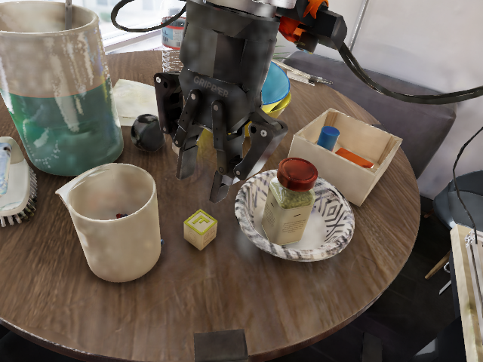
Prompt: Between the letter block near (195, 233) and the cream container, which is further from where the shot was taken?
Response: the letter block

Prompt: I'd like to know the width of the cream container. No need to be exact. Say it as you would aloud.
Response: eight centimetres

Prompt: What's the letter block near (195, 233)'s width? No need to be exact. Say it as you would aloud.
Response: four centimetres

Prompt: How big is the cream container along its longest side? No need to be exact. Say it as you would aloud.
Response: twelve centimetres

